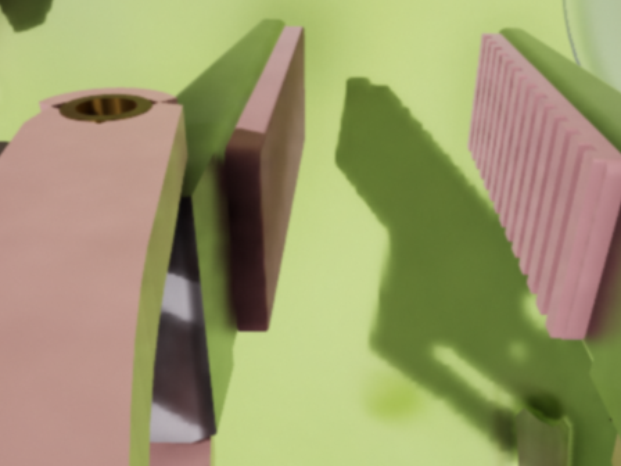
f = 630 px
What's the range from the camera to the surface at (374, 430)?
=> 154 millimetres
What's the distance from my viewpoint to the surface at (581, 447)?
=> 153 millimetres
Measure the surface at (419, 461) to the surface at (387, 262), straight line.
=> 53 millimetres
